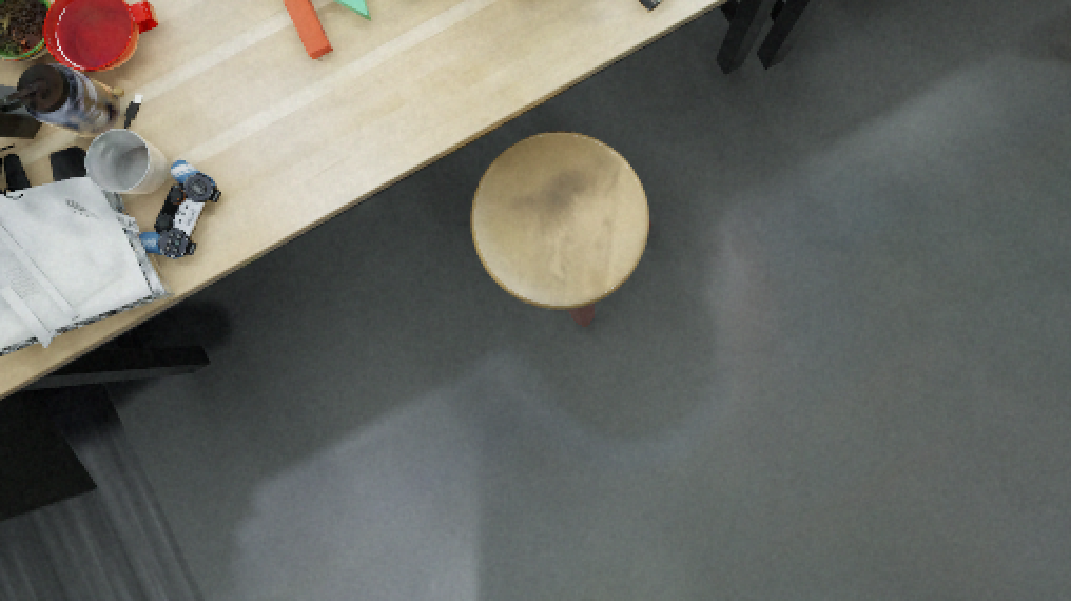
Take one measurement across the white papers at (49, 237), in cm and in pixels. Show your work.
Real size ≈ 23.6 cm
Opposite edges: (36, 185), (71, 326)
Apparent size = sqrt((71 - 36)^2 + (326 - 185)^2) = 145 px
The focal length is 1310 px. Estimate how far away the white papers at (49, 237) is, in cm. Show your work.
Depth = focal length * real size / apparent size = 1310 * 23.6 / 145 = 213.2 cm
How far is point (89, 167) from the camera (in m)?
2.009
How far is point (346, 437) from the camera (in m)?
3.073
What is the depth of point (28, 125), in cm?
208.4
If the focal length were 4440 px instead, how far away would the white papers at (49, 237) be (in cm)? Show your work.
Depth = focal length * real size / apparent size = 4440 * 23.6 / 145 = 722.6 cm
